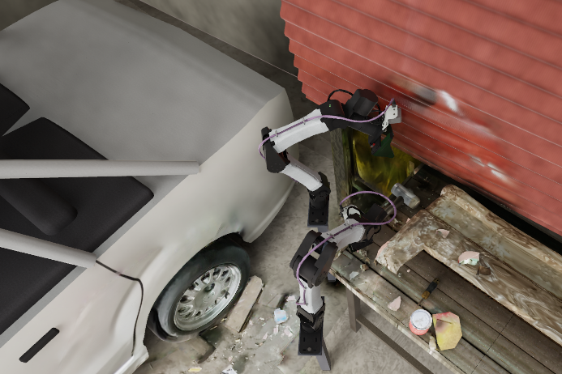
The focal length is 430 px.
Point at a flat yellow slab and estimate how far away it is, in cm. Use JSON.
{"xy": [450, 329], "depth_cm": 146.6}
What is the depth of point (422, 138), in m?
1.53
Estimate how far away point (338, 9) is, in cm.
130.8
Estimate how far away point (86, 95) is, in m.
1.86
